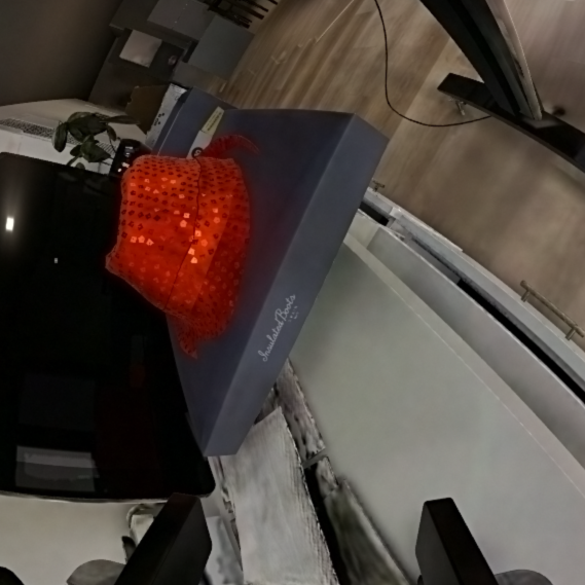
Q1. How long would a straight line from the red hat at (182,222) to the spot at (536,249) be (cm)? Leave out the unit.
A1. 74.0

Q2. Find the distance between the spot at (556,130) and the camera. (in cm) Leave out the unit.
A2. 44.5

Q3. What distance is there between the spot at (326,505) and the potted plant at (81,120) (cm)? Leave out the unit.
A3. 133.3

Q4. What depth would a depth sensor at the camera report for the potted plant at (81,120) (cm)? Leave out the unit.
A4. 91.4

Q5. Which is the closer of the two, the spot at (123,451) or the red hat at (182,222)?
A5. red hat at (182,222)

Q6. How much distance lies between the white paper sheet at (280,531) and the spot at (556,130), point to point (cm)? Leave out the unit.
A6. 79.3

